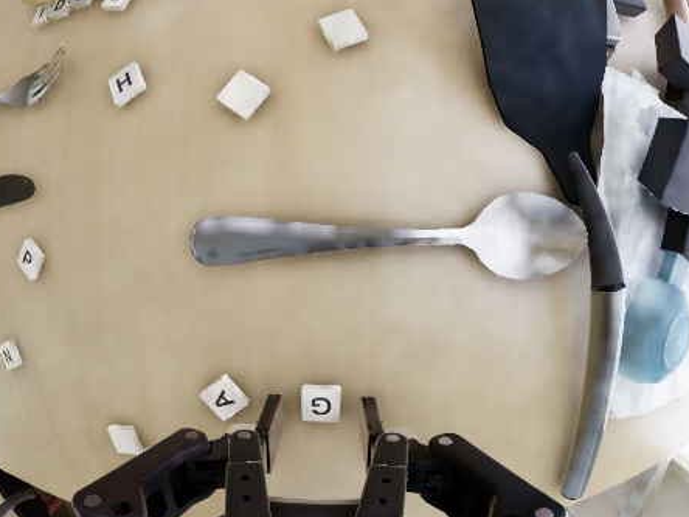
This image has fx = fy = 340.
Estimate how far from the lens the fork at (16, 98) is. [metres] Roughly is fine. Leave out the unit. 0.13
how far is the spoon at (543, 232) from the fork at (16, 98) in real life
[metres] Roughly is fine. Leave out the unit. 0.34
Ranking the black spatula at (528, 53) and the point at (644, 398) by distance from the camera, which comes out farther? point at (644, 398)
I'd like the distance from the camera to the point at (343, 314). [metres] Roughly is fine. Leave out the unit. 0.16
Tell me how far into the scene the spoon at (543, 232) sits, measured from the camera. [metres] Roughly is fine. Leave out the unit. 0.15
